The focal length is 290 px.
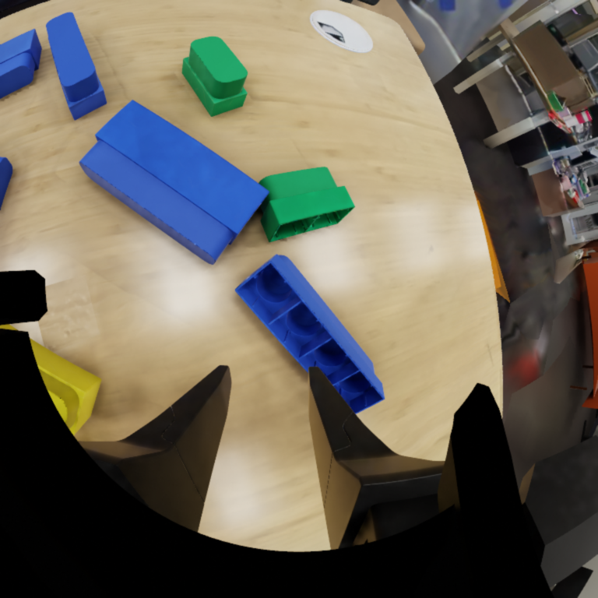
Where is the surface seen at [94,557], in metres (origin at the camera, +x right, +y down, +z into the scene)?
(-0.016, 0.020, 0.012)

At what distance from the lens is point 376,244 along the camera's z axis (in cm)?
25.5

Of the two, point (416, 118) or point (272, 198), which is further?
point (416, 118)

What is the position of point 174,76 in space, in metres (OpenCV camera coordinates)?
(-0.110, -0.197, 0.190)

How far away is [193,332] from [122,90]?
0.22 metres

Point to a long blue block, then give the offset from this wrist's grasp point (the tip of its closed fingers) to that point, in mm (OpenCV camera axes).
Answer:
(308, 318), offset (20, -18, 102)

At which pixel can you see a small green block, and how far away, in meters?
(218,72), 0.166 meters

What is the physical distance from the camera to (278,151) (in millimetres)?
223

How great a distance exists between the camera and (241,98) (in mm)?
199

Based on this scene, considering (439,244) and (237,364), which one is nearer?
(237,364)

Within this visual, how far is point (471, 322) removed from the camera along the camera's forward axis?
30.4 cm

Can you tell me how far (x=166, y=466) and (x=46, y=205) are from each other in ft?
0.69

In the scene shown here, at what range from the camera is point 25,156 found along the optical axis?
141 millimetres

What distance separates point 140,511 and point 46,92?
321mm

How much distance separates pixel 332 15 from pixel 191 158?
32.7cm

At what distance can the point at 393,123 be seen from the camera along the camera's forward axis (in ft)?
0.91

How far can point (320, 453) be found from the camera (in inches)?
3.41

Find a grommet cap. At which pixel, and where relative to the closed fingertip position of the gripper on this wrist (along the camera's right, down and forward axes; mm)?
(354, 34), offset (86, -383, 150)

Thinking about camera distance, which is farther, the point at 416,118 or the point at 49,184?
the point at 416,118

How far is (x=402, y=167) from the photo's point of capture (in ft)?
0.91

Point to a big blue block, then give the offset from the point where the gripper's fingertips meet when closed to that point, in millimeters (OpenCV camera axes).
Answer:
(210, 187), offset (-43, -104, 50)
